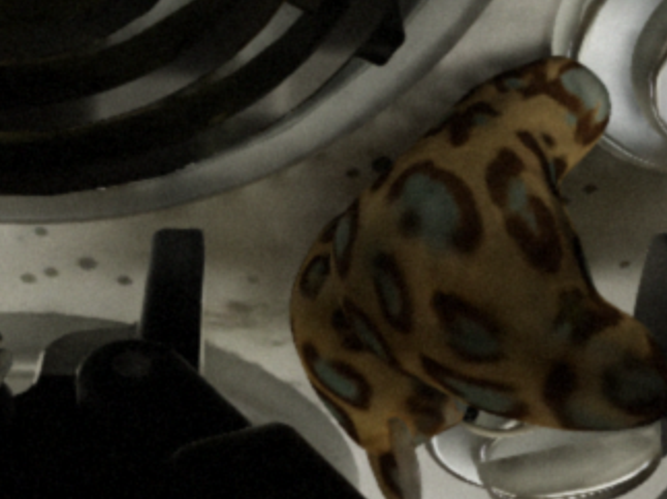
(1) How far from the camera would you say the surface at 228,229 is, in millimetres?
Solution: The camera is 184 millimetres from the surface at 228,229.
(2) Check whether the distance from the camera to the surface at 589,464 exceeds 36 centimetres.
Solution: no
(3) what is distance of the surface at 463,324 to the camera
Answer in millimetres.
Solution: Somewhere near 138 millimetres.
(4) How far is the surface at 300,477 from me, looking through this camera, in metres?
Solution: 0.095 metres, roughly.
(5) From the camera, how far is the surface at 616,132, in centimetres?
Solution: Roughly 16.6 centimetres from the viewpoint.
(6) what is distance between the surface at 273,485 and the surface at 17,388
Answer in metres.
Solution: About 0.111 metres apart.
